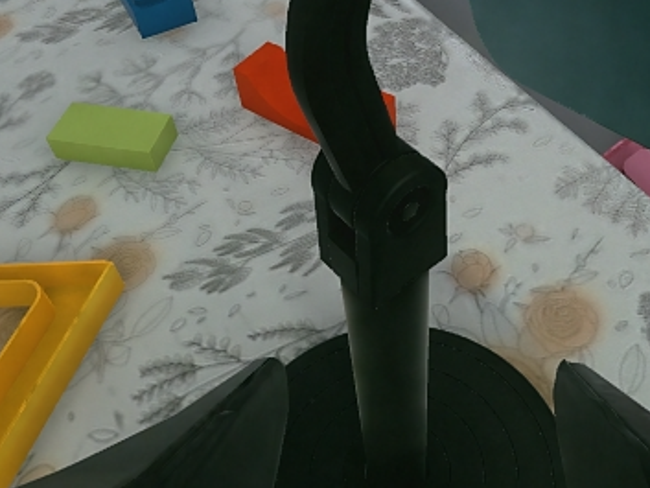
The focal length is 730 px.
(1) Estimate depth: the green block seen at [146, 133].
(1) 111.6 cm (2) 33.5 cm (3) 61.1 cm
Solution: 2
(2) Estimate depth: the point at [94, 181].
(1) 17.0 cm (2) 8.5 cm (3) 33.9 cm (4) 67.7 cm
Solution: 3
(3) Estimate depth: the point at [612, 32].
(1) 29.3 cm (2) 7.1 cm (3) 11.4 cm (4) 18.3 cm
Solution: 3
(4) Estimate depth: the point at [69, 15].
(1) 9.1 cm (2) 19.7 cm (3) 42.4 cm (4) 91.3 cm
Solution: 3
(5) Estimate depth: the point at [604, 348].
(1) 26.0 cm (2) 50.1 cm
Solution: 1
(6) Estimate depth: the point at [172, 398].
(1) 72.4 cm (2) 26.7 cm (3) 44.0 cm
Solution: 2
